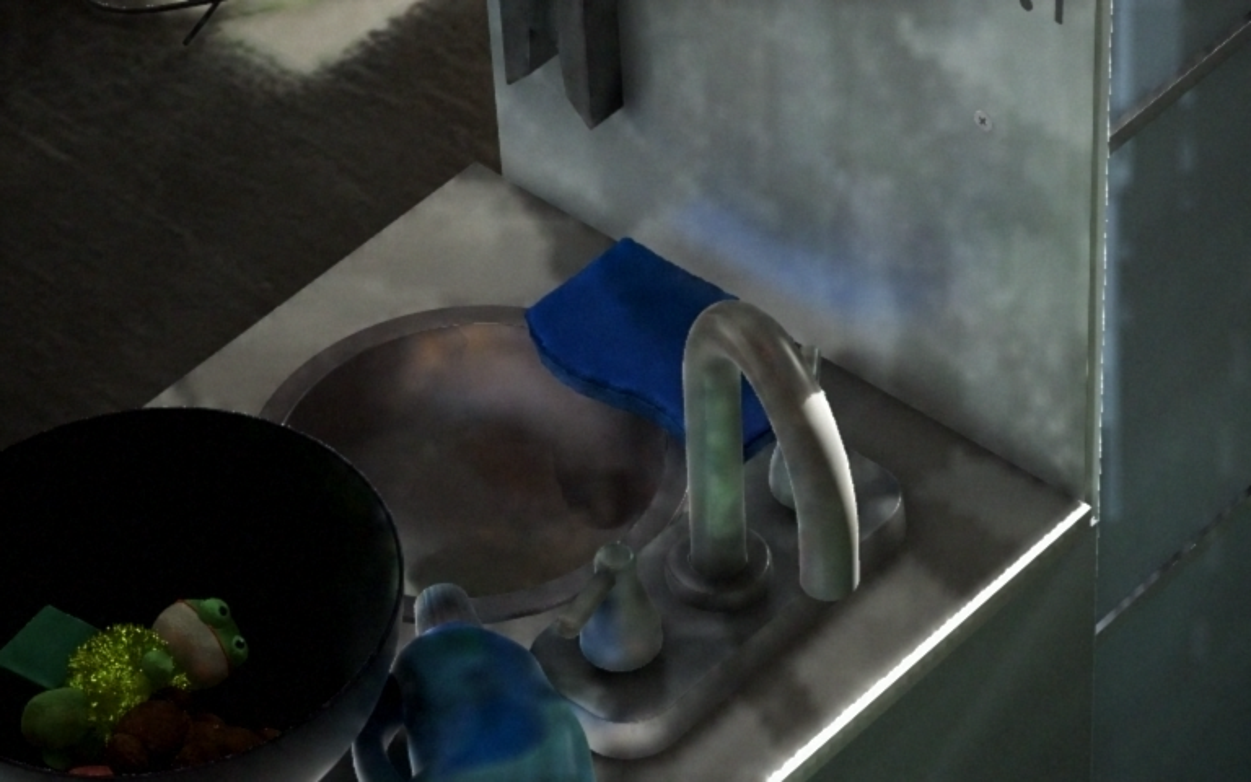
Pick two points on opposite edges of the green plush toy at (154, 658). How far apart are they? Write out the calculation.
Real size: about 7.8 cm
Endpoints: (24, 737), (229, 614)
Size in pixels = sqrt((229 - 24)^2 + (737 - 614)^2) = 239 px
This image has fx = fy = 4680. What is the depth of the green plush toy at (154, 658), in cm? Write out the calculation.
Distance = focal length * real size / size in pixels = 4680 * 7.8 / 239 = 152.7 cm
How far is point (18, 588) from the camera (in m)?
1.594
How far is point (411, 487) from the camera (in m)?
1.759
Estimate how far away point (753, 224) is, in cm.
171.3
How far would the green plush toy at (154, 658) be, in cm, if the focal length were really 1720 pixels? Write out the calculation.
Distance = focal length * real size / size in pixels = 1720 * 7.8 / 239 = 56.1 cm
